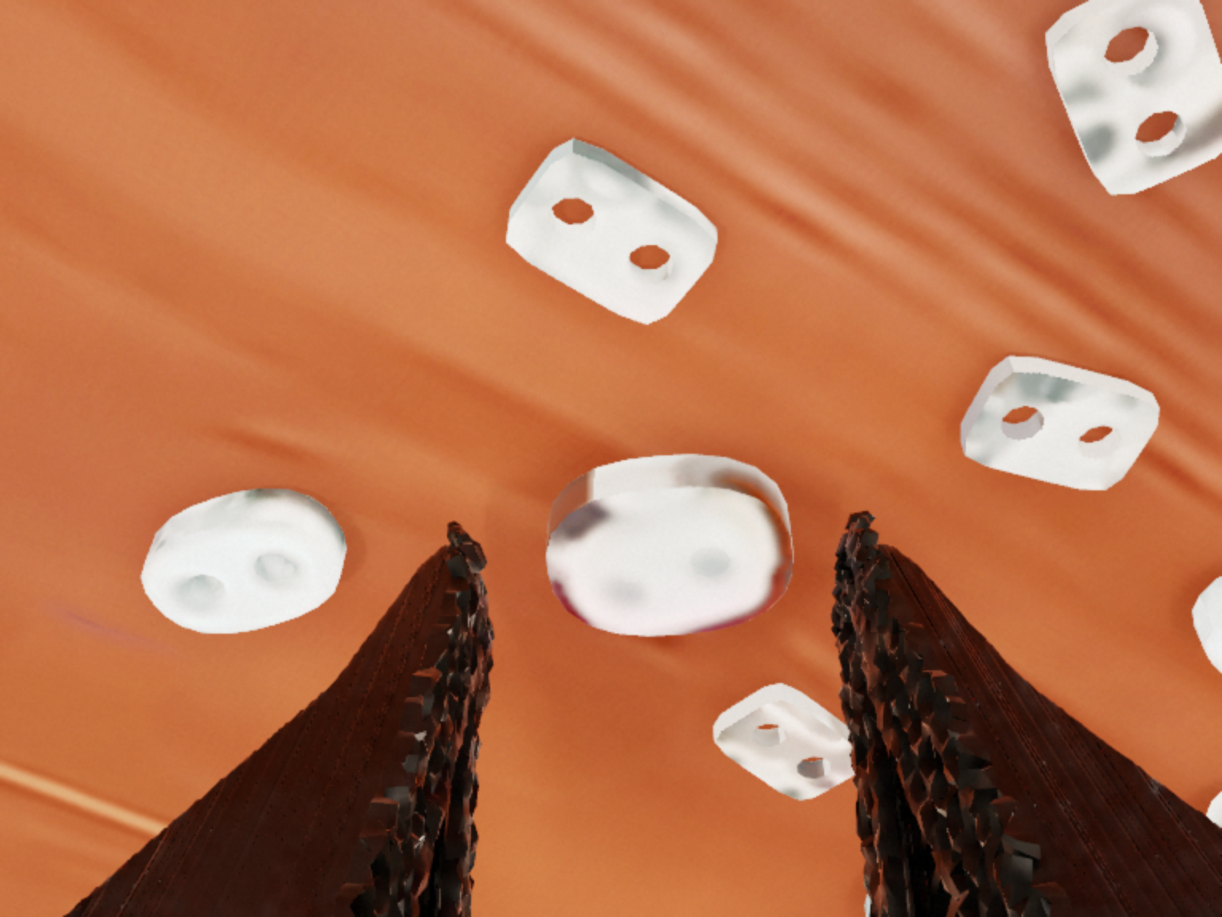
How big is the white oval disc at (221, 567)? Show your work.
Actual size ~ 2.3 cm
Opposite edges: (145, 589), (343, 533)
Size in the image = sqrt((343 - 145)**2 + (589 - 533)**2) = 206 px
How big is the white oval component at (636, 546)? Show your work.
Actual size ~ 2.6 cm
Opposite edges: (546, 552), (792, 538)
Size in the image = sqrt((792 - 546)**2 + (552 - 538)**2) = 246 px
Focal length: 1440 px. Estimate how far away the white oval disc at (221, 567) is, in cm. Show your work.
Distance = focal length * actual size / size in the image = 1440 * 2.3 / 206 = 16.1 cm
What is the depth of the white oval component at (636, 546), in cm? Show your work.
Distance = focal length * actual size / size in the image = 1440 * 2.6 / 246 = 15.2 cm
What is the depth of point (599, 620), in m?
0.16
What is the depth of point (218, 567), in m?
0.16
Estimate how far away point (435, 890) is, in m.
0.13
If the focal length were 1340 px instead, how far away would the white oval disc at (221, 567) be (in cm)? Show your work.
Distance = focal length * actual size / size in the image = 1340 * 2.3 / 206 = 15.0 cm
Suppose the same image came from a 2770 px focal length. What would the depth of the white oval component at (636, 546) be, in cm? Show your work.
Distance = focal length * actual size / size in the image = 2770 * 2.6 / 246 = 29.3 cm
